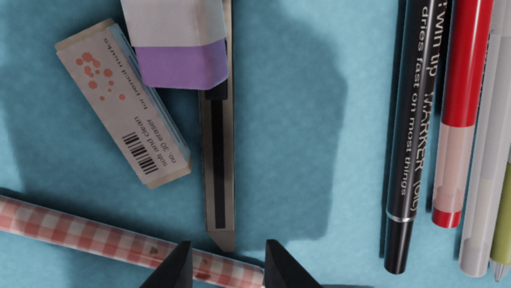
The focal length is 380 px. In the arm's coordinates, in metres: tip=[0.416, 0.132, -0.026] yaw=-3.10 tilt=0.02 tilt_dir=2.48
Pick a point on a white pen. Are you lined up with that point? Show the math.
White pen: at (491, 188)
Going straight down, the gripper lands at: (227, 210)
Gap right in the image ≈ 0.093 m
Gap up in the image ≈ 0.011 m
Image right, in the arm's axes = (cos(yaw), sin(yaw)) = (cos(-3.10), sin(-3.10)) = (-0.999, -0.042)
Image up, in the arm's axes = (-sin(yaw), cos(yaw)) = (0.042, -0.999)
Move = gap right * image right + gap up * image up = 0.093 * (-0.999, -0.042) + 0.011 * (0.042, -0.999) = (-0.092, -0.015) m
New position = tip + move = (0.416, 0.132) + (-0.092, -0.015) = (0.324, 0.117) m
Distance to move = sqrt((-0.092)^2 + (-0.015)^2) = 0.093 m
Lined up (within 0.02 m)? 0.093 >= 0.02, so no
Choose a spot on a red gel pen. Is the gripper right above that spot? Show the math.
Red gel pen: at (456, 144)
Going straight down, the gripper lands at: (227, 210)
Gap right in the image ≈ 0.075 m
Gap up in the image ≈ 0.029 m
Image right, in the arm's axes = (cos(yaw), sin(yaw)) = (cos(-3.10), sin(-3.10)) = (-0.999, -0.042)
Image up, in the arm's axes = (-sin(yaw), cos(yaw)) = (0.042, -0.999)
Move = gap right * image right + gap up * image up = 0.075 * (-0.999, -0.042) + 0.029 * (0.042, -0.999) = (-0.074, -0.032) m
New position = tip + move = (0.416, 0.132) + (-0.074, -0.032) = (0.342, 0.100) m
Distance to move = sqrt((-0.074)^2 + (-0.032)^2) = 0.081 m
Lined up (within 0.02 m)? 0.081 >= 0.02, so no
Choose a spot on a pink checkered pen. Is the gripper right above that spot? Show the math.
Pink checkered pen: at (141, 247)
Going straight down, the gripper lands at: (227, 210)
Gap right in the image ≈ -0.031 m
Gap up in the image ≈ -0.012 m
Image right, in the arm's axes = (cos(yaw), sin(yaw)) = (cos(-3.10), sin(-3.10)) = (-0.999, -0.042)
Image up, in the arm's axes = (-sin(yaw), cos(yaw)) = (0.042, -0.999)
Move = gap right * image right + gap up * image up = -0.031 * (-0.999, -0.042) + (-0.012) * (0.042, -0.999) = (0.030, 0.013) m
New position = tip + move = (0.416, 0.132) + (0.030, 0.013) = (0.446, 0.145) m
Distance to move = sqrt(0.030^2 + 0.013^2) = 0.033 m
Lined up (within 0.02 m)? 0.033 >= 0.02, so no
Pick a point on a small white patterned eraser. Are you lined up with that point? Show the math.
Small white patterned eraser: at (161, 146)
Going straight down, the gripper lands at: (227, 210)
Gap right in the image ≈ -0.021 m
Gap up in the image ≈ 0.029 m
Image right, in the arm's axes = (cos(yaw), sin(yaw)) = (cos(-3.10), sin(-3.10)) = (-0.999, -0.042)
Image up, in the arm's axes = (-sin(yaw), cos(yaw)) = (0.042, -0.999)
Move = gap right * image right + gap up * image up = -0.021 * (-0.999, -0.042) + 0.029 * (0.042, -0.999) = (0.022, -0.028) m
New position = tip + move = (0.416, 0.132) + (0.022, -0.028) = (0.438, 0.104) m
Distance to move = sqrt(0.022^2 + (-0.028)^2) = 0.036 m
Lined up (within 0.02 m)? 0.036 >= 0.02, so no
